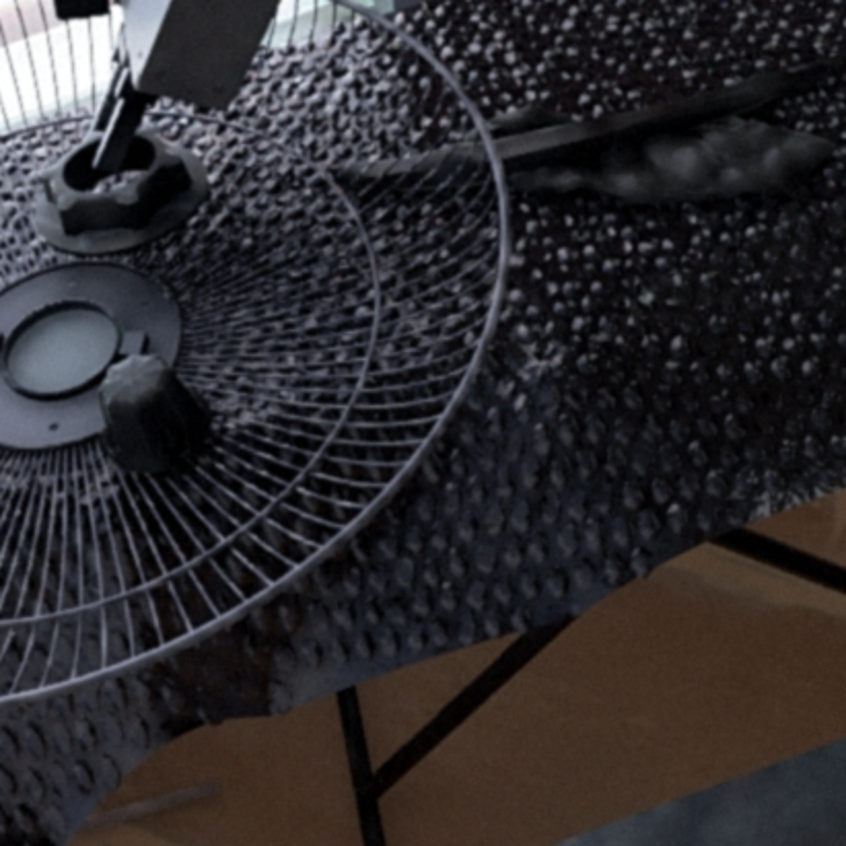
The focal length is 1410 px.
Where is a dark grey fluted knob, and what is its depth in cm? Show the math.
Position in the image: (138, 410)
Edge pixels: (106, 377), (187, 457)
Size in pixels = √((187 - 106)² + (457 - 377)²) = 114 px
Real size ≈ 4.8 cm
Depth = focal length · real size / size in pixels = 1410 · 4.8 / 114 = 59.4 cm
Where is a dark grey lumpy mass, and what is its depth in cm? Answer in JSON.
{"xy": [674, 157], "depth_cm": 66.7}
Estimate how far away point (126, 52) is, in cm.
61.4
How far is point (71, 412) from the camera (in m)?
0.63
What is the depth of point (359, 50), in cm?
77.9
